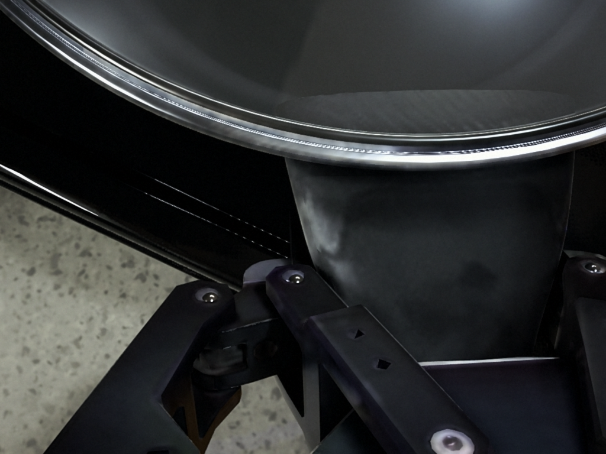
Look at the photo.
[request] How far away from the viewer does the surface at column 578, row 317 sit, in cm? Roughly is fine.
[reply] 10cm
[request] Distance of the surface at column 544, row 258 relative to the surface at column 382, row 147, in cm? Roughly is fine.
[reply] 4cm
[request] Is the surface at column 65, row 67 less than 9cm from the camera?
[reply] no
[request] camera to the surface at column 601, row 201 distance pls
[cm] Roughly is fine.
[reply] 21cm
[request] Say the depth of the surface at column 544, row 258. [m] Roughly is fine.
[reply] 0.13m
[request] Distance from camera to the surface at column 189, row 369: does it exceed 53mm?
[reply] yes
